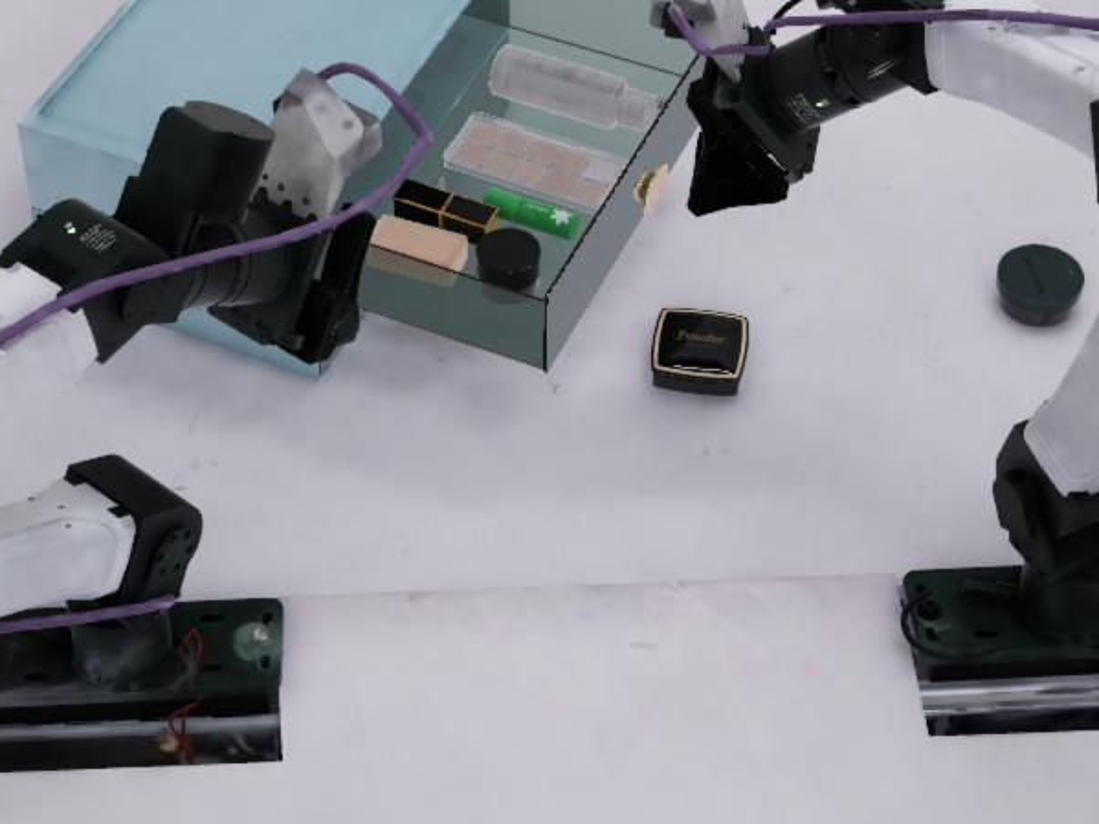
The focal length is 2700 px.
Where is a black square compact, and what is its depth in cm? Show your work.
Position in the image: (699, 338)
Endpoints: (651, 346), (746, 357)
Span in pixels = √((746 − 651)² + (357 − 346)²) = 96 px
Actual span ≈ 6.7 cm
Distance = focal length × actual span ÷ span in pixels = 2700 × 6.7 ÷ 96 = 188.4 cm
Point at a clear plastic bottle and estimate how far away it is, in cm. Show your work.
Position in the image: (577, 94)
Endpoints: (491, 66), (617, 104)
Span in pixels = √((617 − 491)² + (104 − 66)²) = 132 px
Actual span ≈ 10.0 cm
Distance = focal length × actual span ÷ span in pixels = 2700 × 10.0 ÷ 132 = 204.5 cm
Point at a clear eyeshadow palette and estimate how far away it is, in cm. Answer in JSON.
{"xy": [503, 142], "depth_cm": 196.9}
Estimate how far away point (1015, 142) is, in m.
2.100
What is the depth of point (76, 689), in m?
1.712
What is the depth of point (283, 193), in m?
1.658
